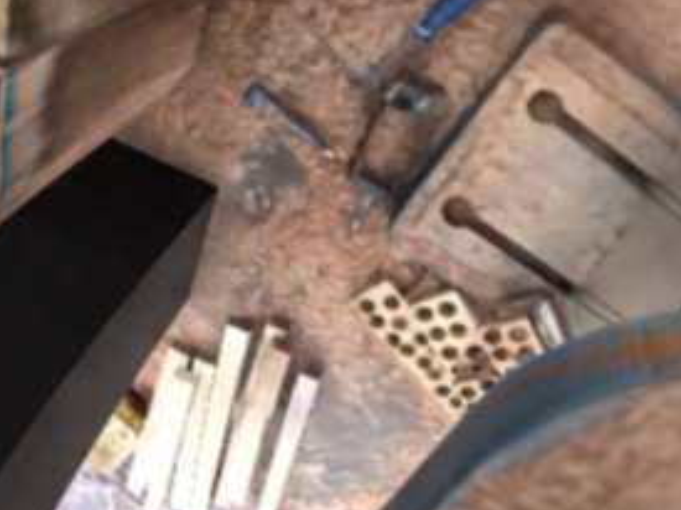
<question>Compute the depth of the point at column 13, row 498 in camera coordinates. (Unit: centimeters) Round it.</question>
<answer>37 centimeters</answer>
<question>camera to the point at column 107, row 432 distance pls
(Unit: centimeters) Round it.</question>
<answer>82 centimeters</answer>
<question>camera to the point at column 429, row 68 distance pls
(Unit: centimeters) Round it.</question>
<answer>52 centimeters</answer>
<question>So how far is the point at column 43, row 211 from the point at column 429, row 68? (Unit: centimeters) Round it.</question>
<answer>33 centimeters</answer>
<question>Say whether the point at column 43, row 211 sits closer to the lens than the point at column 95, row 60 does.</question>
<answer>no</answer>
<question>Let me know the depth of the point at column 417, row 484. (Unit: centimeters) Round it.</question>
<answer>18 centimeters</answer>
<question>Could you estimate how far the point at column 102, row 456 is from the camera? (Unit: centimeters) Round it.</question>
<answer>84 centimeters</answer>
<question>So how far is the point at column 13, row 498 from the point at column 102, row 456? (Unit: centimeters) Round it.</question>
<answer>49 centimeters</answer>
